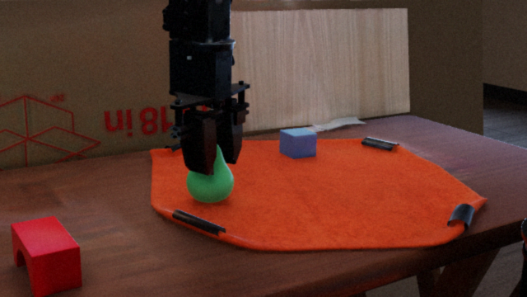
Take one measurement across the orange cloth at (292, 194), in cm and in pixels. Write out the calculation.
Physical span ≈ 29.8 cm
Edge pixels: (150, 198), (473, 190)
Apparent span = sqrt((473 - 150)^2 + (198 - 190)^2) = 323 px
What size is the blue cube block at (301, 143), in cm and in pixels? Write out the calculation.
Physical span ≈ 4.2 cm
Edge pixels: (279, 143), (317, 143)
Apparent span = 317 - 279 = 38 px
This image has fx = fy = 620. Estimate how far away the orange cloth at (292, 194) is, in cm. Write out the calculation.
Distance from the camera = focal length * physical span / apparent span = 620 * 29.8 / 323 = 57.2 cm
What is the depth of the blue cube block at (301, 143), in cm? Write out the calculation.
Distance from the camera = focal length * physical span / apparent span = 620 * 4.2 / 38 = 68.5 cm
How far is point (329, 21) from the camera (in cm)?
81.2
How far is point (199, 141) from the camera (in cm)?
49.1
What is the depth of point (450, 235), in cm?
47.5
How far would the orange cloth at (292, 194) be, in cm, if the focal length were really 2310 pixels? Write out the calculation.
Distance from the camera = focal length * physical span / apparent span = 2310 * 29.8 / 323 = 213.1 cm
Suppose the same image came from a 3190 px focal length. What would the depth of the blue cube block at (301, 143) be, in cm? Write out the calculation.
Distance from the camera = focal length * physical span / apparent span = 3190 * 4.2 / 38 = 352.6 cm
